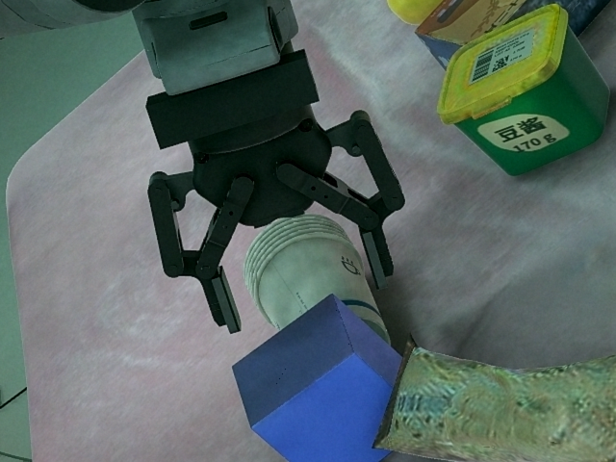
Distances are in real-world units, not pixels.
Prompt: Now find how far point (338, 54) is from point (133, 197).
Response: roughly 8.7 inches

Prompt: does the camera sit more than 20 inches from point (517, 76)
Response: yes

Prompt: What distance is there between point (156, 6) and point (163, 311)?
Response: roughly 15.5 inches

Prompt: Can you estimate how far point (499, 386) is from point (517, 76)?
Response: roughly 8.9 inches

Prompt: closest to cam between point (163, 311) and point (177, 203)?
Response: point (177, 203)

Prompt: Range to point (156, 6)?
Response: roughly 38.8 inches

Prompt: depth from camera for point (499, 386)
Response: roughly 36.7 inches

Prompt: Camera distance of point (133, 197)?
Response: roughly 59.6 inches

